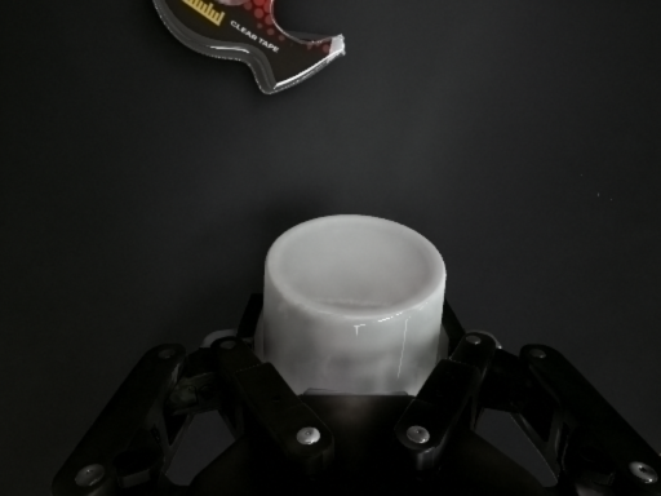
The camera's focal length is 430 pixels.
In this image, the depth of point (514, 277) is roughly 29 centimeters.
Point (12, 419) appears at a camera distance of 23 centimeters.
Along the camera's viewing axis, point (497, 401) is 15 centimeters out.
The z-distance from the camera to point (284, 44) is 20 centimeters.
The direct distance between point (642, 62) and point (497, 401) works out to 25 centimeters.
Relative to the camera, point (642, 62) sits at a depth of 27 centimeters.
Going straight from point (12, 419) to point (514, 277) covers 31 centimeters.
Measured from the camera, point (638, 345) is 35 centimeters away.
